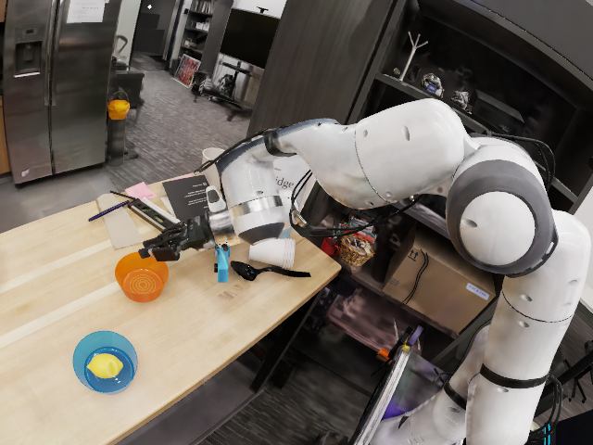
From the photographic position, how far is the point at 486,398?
0.306 m

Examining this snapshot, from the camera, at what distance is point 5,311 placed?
401mm

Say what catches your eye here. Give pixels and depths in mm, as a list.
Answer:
- black spirit level (137, 203): 781 mm
- carton (473, 287): 1041 mm
- black spoon (250, 273): 743 mm
- orange bowl (134, 276): 610 mm

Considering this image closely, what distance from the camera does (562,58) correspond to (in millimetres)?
587

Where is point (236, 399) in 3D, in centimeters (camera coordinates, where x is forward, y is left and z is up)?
(134.3, 30.3, -89.6)

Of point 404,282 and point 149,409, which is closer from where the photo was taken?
point 149,409

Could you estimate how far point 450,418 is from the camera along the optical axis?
40.6 cm

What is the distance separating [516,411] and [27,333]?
82.5 cm

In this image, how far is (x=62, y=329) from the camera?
1.460 feet

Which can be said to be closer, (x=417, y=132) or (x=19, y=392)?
(x=417, y=132)

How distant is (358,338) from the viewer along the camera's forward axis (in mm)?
1409

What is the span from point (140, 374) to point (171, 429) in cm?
98.4

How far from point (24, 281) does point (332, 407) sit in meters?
1.546

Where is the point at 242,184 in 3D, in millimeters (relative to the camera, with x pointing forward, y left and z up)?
(497, 90, 64)

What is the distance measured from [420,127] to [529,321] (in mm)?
251

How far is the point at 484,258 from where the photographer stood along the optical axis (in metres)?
0.227

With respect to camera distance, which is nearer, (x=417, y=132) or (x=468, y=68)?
(x=417, y=132)

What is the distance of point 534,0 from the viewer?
0.553 metres
